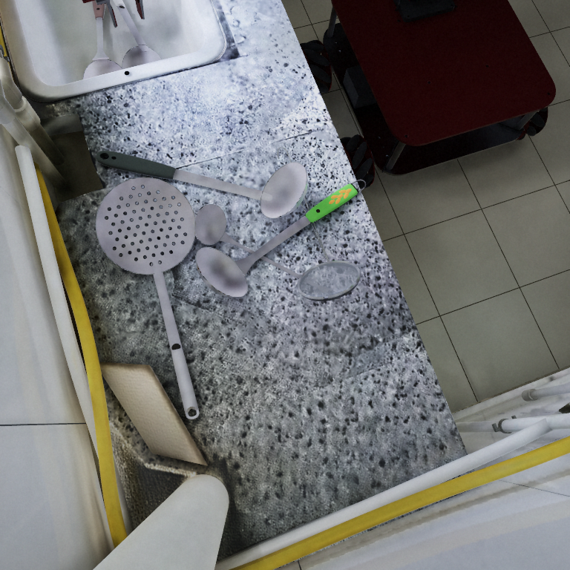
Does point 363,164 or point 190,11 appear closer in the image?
point 190,11

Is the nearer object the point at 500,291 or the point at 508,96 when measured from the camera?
the point at 508,96

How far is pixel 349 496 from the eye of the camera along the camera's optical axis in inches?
27.15

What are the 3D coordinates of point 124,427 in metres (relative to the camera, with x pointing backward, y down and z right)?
(-0.694, 0.199, -0.225)

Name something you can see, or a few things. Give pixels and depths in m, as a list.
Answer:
- dark handled steel ladle (289, 185): 0.792 m
- steel perforated skimmer (111, 200): 0.710 m
- off-white water pipes (15, 119): 0.667 m
- green handled steel ladle (217, 275): 0.746 m
- small steel ladle (216, 228): 0.776 m
- mesh strainer (337, 279): 0.748 m

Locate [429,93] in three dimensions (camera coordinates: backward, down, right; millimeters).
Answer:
(-1445, -557, 421)

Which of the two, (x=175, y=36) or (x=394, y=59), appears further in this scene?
(x=394, y=59)

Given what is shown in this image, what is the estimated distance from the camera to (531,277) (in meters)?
1.679

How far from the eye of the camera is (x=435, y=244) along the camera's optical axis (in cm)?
168.8

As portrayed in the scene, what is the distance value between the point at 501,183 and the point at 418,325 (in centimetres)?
61.8

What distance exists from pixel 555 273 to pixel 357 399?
1280 millimetres

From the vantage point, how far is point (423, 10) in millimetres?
1504

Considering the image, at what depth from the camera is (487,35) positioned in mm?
1514

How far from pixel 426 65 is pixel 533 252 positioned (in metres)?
0.731

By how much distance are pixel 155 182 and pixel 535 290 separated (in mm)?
1411

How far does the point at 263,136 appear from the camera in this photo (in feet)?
2.718

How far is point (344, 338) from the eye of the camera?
748 millimetres

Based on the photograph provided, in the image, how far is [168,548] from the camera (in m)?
0.299
